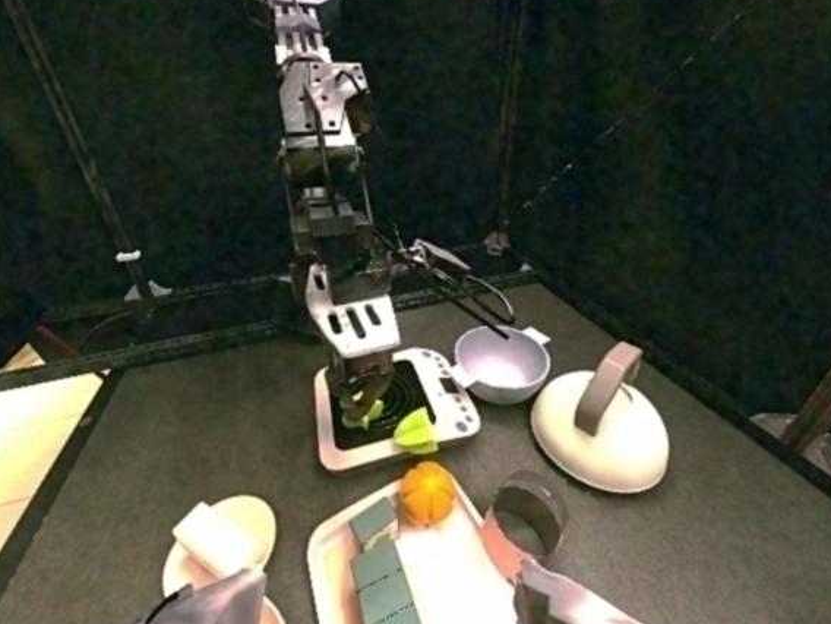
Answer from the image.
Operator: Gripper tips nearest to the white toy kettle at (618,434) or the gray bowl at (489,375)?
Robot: The closer one is the white toy kettle.
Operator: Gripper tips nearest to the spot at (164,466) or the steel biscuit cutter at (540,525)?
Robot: The closer one is the steel biscuit cutter at (540,525).
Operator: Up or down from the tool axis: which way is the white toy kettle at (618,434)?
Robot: To aim directly at the white toy kettle at (618,434), the end effector must shift, in its own frame, down.
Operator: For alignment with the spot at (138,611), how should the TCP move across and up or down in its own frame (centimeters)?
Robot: To center the spot at (138,611) on the tool axis, the gripper moves 21.3cm to the left and 19.3cm down.
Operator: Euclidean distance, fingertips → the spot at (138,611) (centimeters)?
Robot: I'd put it at 34.2cm.
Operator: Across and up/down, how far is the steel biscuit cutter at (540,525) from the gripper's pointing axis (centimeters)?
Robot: The alignment correction needed for the steel biscuit cutter at (540,525) in gripper coordinates is 11.7cm to the right and 15.3cm down.
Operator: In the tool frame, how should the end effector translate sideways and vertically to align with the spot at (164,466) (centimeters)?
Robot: To line the gripper up with the spot at (164,466) in its own frame, it should move 26.9cm to the left and 13.7cm down.
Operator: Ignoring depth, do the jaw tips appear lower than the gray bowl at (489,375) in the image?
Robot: Yes.
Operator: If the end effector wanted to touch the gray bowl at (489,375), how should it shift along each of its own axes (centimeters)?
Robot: The fingertips will meet the gray bowl at (489,375) after a gripper-frame move of 10.7cm to the right, 6.9cm down and 39.9cm forward.
